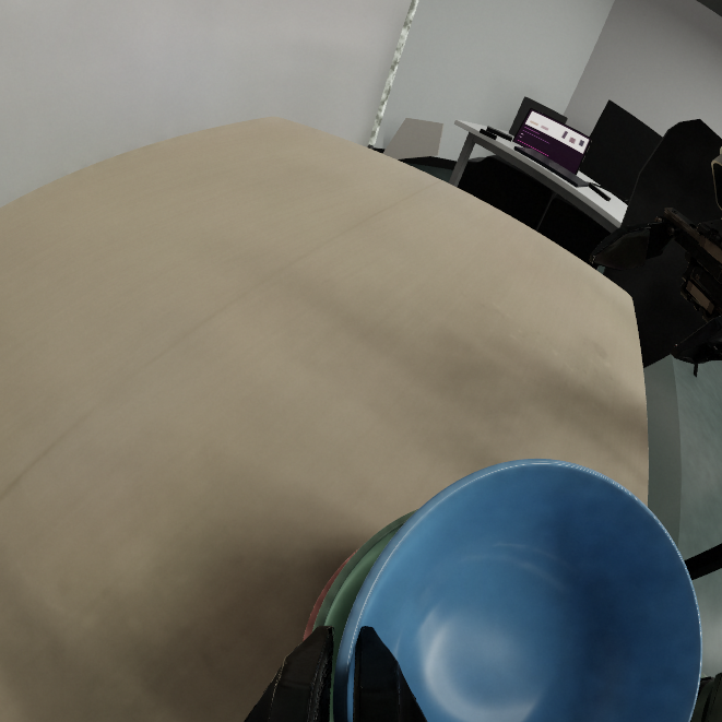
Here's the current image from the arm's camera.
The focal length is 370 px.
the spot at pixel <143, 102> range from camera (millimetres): 548
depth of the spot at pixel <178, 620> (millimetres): 139
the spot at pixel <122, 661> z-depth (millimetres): 115
